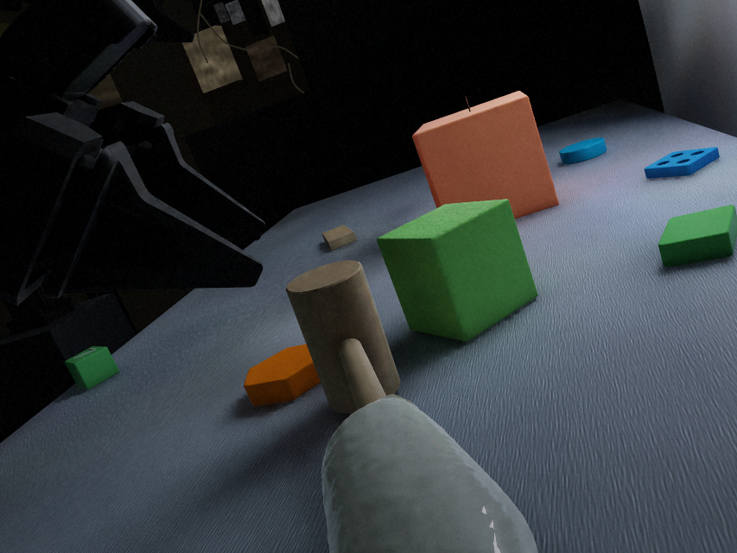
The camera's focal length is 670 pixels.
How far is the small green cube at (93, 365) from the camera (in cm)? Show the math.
True size: about 3.6 cm
Opposite edges: (72, 377), (112, 356)
Size in pixels = sqrt((112 - 72)^2 + (377 - 356)^2) = 45 px
Depth = focal length * true size / size in pixels = 670 * 3.6 / 45 = 53.6 cm
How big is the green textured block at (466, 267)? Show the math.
True size: about 8.0 cm
Opposite edges: (397, 294), (523, 247)
Size in pixels = sqrt((523 - 397)^2 + (294 - 247)^2) = 134 px
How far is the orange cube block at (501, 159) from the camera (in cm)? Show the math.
True size: about 10.2 cm
Opposite edges: (428, 184), (542, 146)
Size in pixels = sqrt((542 - 428)^2 + (184 - 146)^2) = 120 px
Depth = focal length * true size / size in pixels = 670 * 10.2 / 120 = 56.9 cm
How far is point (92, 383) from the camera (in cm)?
53.2
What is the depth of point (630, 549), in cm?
18.9
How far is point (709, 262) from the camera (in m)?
0.359
